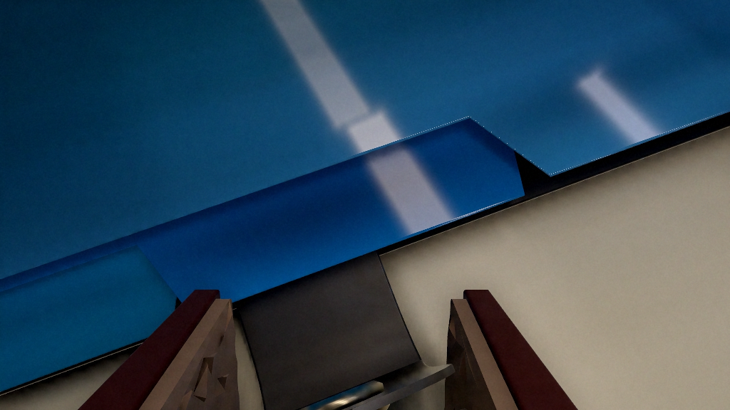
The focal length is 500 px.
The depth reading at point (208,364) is 6 centimeters.
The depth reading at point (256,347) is 8 centimeters.
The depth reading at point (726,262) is 9 centimeters.
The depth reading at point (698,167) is 10 centimeters.
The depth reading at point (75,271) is 9 centimeters.
